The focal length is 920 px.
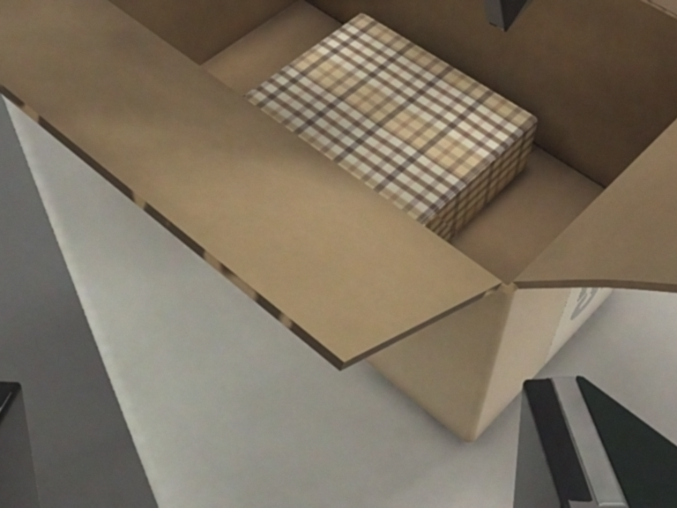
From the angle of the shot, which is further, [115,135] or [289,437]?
[289,437]

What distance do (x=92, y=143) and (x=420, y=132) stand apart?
0.557ft

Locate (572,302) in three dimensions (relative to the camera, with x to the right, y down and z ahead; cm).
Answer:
(8.2, 1.7, 32.3)

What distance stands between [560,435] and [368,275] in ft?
0.470

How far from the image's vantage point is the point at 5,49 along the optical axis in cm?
26.7

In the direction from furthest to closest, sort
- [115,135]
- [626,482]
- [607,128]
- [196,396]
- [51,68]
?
[607,128] > [196,396] > [51,68] > [115,135] > [626,482]

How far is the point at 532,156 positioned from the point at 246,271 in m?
0.229

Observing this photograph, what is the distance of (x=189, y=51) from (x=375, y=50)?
0.299ft

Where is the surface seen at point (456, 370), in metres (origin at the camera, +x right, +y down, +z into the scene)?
(0.039, 0.039, 0.304)

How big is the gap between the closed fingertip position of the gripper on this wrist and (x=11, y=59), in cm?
19.7

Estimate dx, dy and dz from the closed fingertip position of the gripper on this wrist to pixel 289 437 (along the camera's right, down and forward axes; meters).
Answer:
(-0.011, 0.042, 0.231)

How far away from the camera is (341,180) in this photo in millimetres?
273

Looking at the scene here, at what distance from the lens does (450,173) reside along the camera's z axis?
36.4cm

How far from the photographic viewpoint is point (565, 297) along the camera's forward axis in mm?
310

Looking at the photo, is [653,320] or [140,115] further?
[653,320]

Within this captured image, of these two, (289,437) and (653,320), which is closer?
(289,437)

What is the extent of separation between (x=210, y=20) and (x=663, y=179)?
247 millimetres

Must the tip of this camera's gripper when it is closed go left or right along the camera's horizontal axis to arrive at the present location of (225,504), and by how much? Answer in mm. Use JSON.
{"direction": "left", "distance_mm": 33}

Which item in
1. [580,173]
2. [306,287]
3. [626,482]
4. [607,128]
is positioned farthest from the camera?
[580,173]

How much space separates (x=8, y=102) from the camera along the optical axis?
17.31 inches

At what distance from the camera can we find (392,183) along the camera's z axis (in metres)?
0.361

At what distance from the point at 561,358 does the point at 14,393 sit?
287 millimetres

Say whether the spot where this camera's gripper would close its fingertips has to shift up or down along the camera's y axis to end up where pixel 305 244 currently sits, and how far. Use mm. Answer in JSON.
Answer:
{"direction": "up", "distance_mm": 28}

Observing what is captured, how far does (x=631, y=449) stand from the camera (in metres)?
0.087

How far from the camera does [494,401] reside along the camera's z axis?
0.320m

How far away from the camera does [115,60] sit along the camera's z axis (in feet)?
0.942

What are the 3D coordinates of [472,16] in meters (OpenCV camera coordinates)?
(0.057, -0.102, 0.394)
